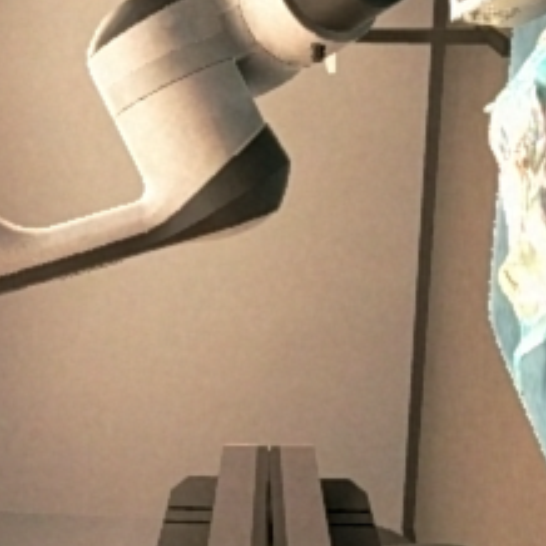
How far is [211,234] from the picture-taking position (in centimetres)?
70.5

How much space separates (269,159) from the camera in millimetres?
696

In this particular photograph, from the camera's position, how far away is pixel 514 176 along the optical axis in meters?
0.68

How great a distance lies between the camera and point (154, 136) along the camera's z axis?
68.6 centimetres

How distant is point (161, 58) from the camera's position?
0.67 m

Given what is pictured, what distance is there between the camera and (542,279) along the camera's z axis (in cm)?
64.7
